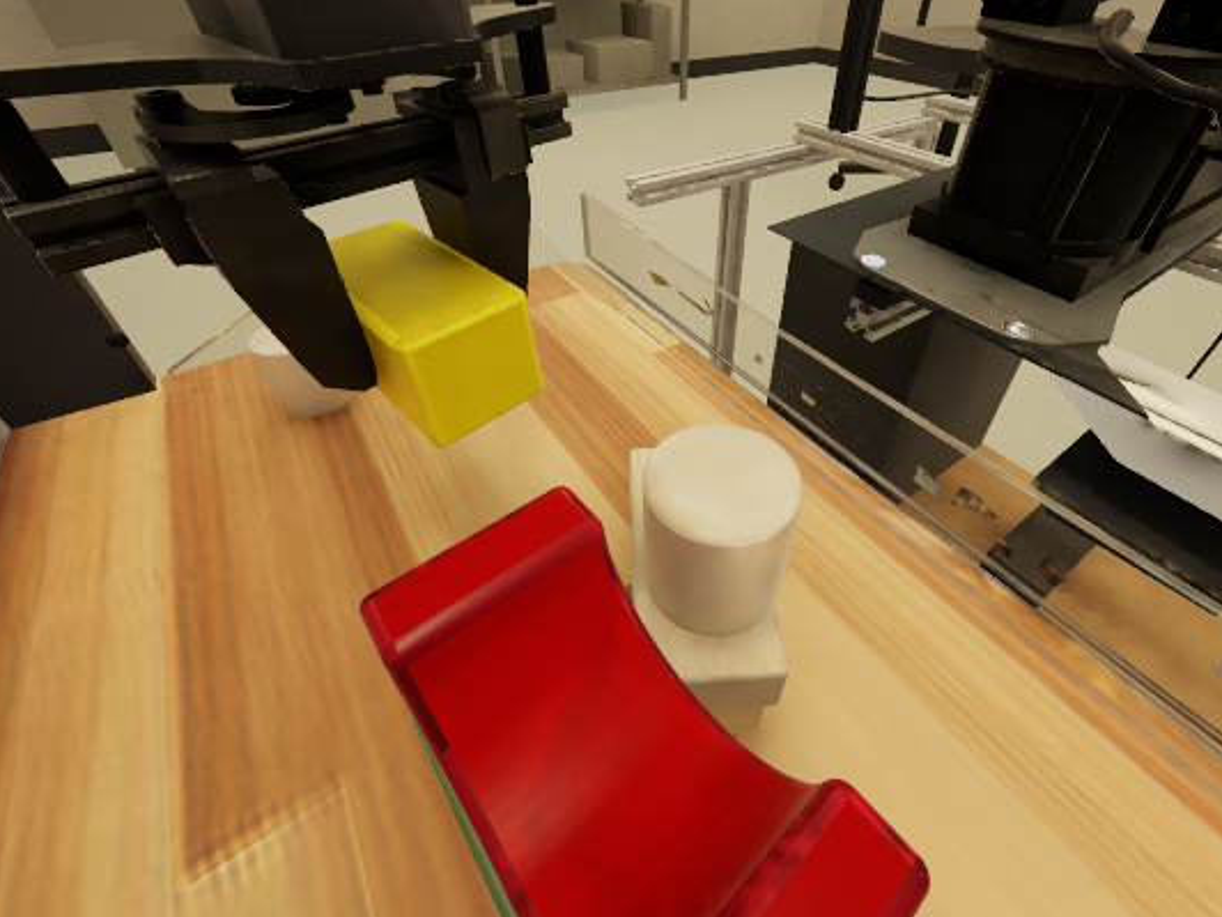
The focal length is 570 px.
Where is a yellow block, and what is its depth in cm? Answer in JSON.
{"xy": [453, 332], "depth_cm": 11.2}
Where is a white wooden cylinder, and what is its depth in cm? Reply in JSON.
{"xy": [704, 518], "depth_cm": 9.2}
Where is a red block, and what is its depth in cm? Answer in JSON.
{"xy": [485, 683], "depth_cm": 7.0}
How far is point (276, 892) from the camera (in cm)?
11.2
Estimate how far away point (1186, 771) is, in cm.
13.2
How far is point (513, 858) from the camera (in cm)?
6.3
